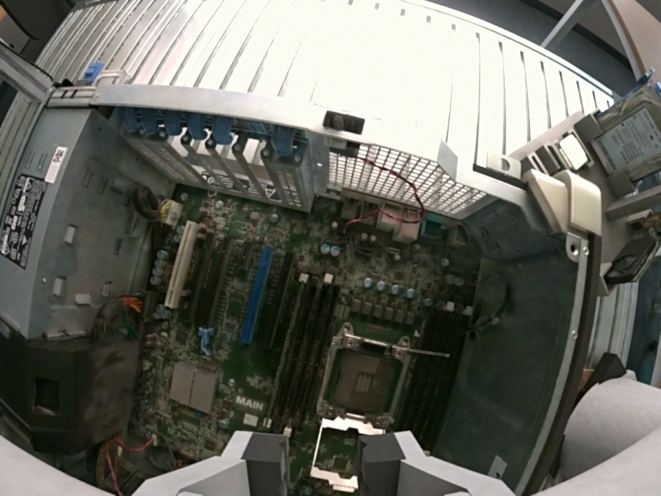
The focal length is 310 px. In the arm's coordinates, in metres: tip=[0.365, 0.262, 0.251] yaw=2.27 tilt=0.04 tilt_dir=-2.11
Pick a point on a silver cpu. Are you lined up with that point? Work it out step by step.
Silver cpu: pixel (563, 146)
Spot straight below the gripper: (325, 343)
Offset right in the image ≈ 0.309 m
Offset up in the image ≈ 0.223 m
Image right, in the arm's axes = (cos(yaw), sin(yaw)) = (cos(2.27), sin(2.27)) = (-0.644, 0.765)
Image up, in the arm's axes = (-sin(yaw), cos(yaw)) = (-0.765, -0.644)
Move = offset right × image right + offset up × image up = 0.309 × (-0.644, 0.765) + 0.223 × (-0.765, -0.644) = (-0.370, 0.093) m
Target = tip + move = (0.365, 0.262) + (-0.370, 0.093) = (-0.005, 0.355) m
Length of the move = √((-0.370)² + 0.093²) = 0.382 m
Lined up (within 0.02 m)? 0.382 ≥ 0.02, so no
